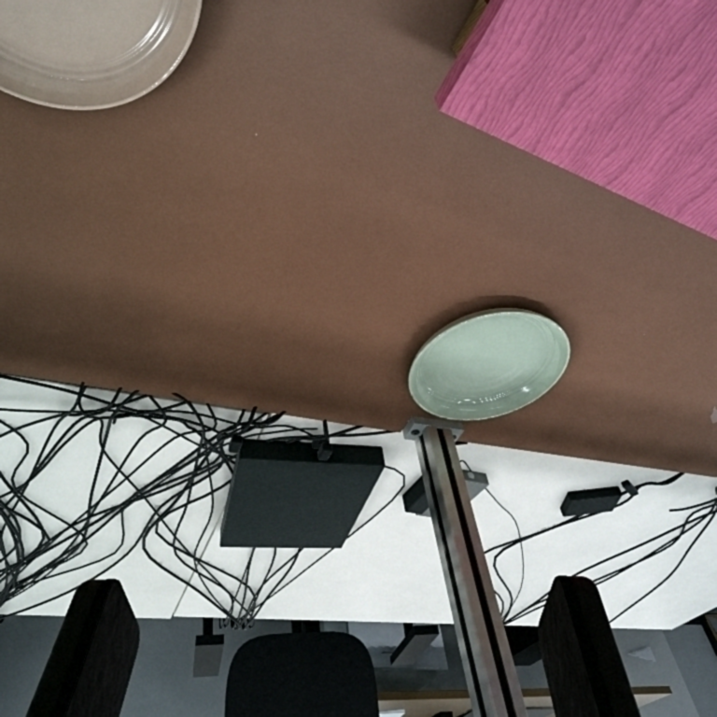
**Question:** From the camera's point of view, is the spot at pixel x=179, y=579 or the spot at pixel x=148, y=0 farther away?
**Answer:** spot at pixel x=179, y=579

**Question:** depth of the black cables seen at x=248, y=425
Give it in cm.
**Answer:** 76.7

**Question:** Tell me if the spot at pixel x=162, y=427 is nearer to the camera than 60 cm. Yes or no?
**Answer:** No

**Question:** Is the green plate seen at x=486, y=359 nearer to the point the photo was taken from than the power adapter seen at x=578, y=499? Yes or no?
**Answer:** Yes

